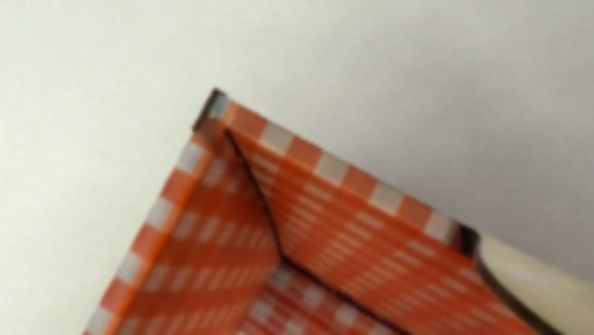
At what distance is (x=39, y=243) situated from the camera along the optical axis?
0.235m

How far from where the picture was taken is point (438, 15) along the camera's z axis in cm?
23.4

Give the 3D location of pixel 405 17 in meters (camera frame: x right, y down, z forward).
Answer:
(0.031, -0.043, 0.234)

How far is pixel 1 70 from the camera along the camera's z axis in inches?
9.31

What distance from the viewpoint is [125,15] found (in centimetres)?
23.6

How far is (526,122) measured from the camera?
9.16 inches

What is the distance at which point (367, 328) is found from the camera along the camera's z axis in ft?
0.730

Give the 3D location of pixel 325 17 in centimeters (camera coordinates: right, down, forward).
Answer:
(0.8, -4.3, 23.5)

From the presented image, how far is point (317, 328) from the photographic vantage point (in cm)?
22.4

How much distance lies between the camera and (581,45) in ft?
0.764

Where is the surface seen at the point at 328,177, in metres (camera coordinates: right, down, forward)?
(0.005, 0.002, 0.136)

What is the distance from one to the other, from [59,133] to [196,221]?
0.107 meters

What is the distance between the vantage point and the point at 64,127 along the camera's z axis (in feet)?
0.773
